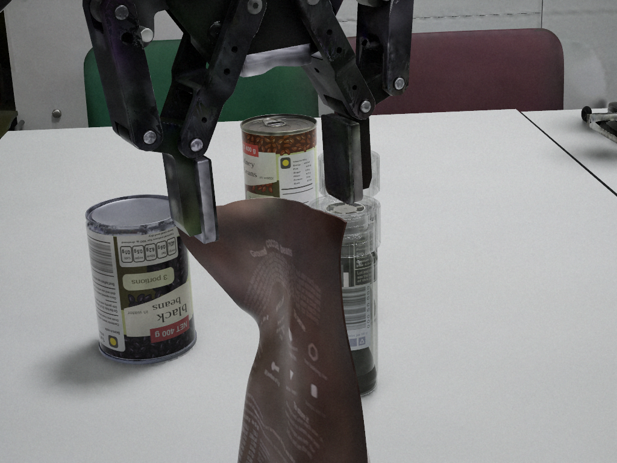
Input: the depth at the can seen at (125, 286)? [centimeters]
Output: 67.4
Input: I want to know how far the point at (394, 24) is from the camera. [centimeters]
Output: 39.9
Input: the point at (313, 212) or the point at (222, 275) nearer to camera
Output: point at (313, 212)
Input: Please report the distance between the lens and the point at (281, 360). [centimeters]
Output: 44.2
Input: In terms of distance from the camera, does the point at (108, 356) exceed the point at (490, 99)?
Output: No.
Input: Please report the distance between the lens and the point at (237, 78). [centimeters]
Output: 36.4
Input: how far the can seen at (125, 286) from the point at (394, 24)
[centimeters]
Output: 34.6
